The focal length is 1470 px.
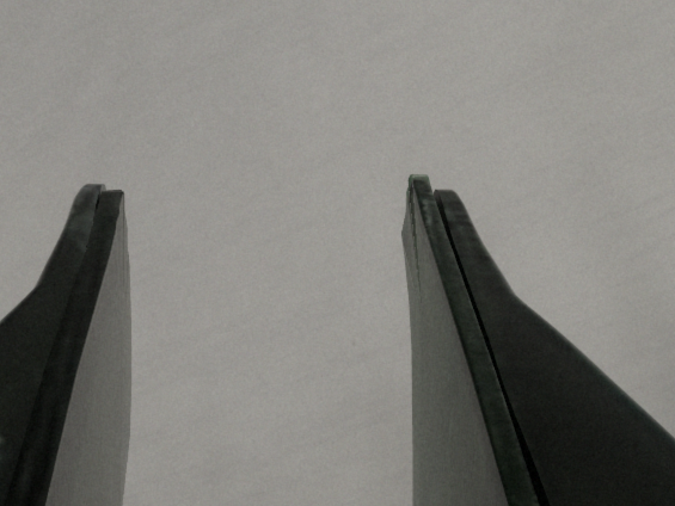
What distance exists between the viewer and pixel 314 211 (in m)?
0.359

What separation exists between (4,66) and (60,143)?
0.084 feet

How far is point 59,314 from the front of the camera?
0.150 metres

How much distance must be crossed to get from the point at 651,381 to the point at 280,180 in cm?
10.0

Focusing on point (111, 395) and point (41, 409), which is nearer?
point (41, 409)

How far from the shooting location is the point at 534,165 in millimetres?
339

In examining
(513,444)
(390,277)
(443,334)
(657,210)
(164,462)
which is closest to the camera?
(513,444)

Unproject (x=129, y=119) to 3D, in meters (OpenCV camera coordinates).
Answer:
(-0.053, -0.034, 0.371)

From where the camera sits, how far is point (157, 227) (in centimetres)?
37.4

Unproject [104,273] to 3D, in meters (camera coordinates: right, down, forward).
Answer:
(-0.025, 0.002, 0.157)

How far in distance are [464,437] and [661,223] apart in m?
0.196

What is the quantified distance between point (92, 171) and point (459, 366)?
24.3 centimetres

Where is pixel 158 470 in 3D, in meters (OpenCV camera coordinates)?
(-0.047, 0.058, 0.385)

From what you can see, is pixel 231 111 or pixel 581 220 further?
pixel 231 111

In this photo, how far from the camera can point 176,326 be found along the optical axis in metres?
0.376

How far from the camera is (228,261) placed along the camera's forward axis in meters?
0.368

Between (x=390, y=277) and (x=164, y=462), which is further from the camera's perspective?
(x=164, y=462)

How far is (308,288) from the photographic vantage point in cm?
36.2

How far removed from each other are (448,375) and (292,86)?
0.208 m

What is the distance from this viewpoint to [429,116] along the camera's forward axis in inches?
13.59

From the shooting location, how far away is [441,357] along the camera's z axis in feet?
0.527

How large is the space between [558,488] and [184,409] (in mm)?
257

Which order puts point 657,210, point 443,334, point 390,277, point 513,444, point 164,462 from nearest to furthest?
point 513,444 → point 443,334 → point 657,210 → point 390,277 → point 164,462
